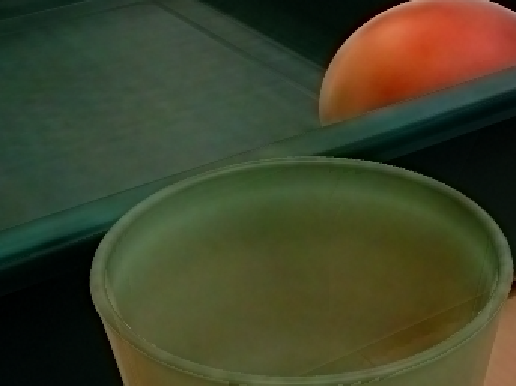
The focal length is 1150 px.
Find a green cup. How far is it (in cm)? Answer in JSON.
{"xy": [270, 292], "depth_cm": 23.0}
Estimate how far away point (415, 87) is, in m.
0.316
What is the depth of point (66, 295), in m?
0.231
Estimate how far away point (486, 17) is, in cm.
32.8
